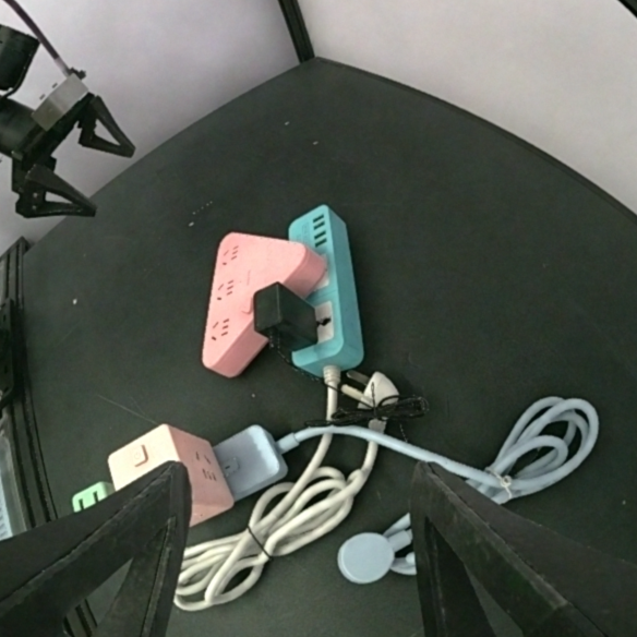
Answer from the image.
How much space is there between your fingertips and the black plug at pixel (273, 315)? Use a full sentence. Answer: Right now, the black plug at pixel (273, 315) is 17.9 cm from the gripper tips.
What's the sideways correction so the jaws line up with the teal power strip at pixel (331, 352)? Use a full sentence. Answer: Seen from the wrist camera, the teal power strip at pixel (331, 352) is offset from the fingertips by 2.3 cm right.
I need to center on the point at (628, 345). Shift left or right? Tell me briefly. Answer: The point at (628, 345) is positioned to the gripper's right.
How close are the fingertips to the white coiled cord at pixel (315, 458), distance-wise? Use a full sentence. Answer: The white coiled cord at pixel (315, 458) sits 18.6 cm from the gripper's fingertips.
